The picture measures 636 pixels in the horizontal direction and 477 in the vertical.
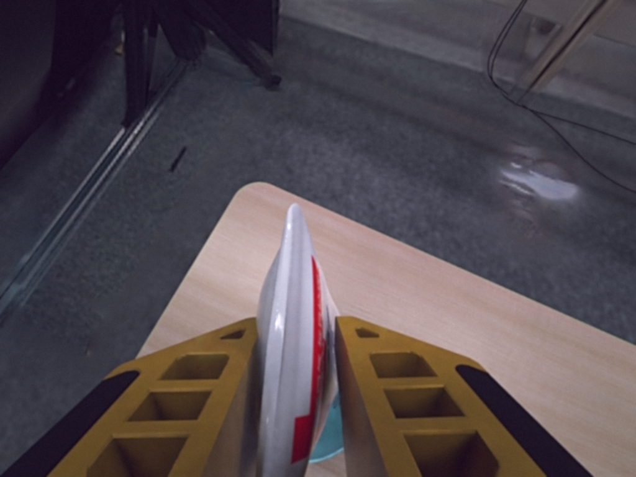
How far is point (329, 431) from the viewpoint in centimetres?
25.2

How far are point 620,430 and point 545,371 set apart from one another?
77mm

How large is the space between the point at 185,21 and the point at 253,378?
1.372 m

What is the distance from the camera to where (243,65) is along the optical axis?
124.8cm

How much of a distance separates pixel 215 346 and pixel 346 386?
3.0cm

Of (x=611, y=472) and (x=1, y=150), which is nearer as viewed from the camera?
(x=611, y=472)

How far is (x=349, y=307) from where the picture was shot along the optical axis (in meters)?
0.339

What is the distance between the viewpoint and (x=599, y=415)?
31.5 cm

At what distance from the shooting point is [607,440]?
0.309 m

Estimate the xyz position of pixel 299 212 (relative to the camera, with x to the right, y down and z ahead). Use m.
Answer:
(-0.004, -0.006, 0.082)

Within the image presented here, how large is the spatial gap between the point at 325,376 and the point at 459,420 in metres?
0.039

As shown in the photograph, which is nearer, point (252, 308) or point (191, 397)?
point (191, 397)

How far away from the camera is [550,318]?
1.125 ft

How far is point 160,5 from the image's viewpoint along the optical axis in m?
1.028

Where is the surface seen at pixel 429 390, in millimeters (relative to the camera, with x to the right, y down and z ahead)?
(20, 27, 61)

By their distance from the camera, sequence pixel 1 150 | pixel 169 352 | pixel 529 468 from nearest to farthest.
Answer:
1. pixel 529 468
2. pixel 169 352
3. pixel 1 150

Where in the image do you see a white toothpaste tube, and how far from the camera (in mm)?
[301,327], 74 mm

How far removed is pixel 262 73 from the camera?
49.93 inches
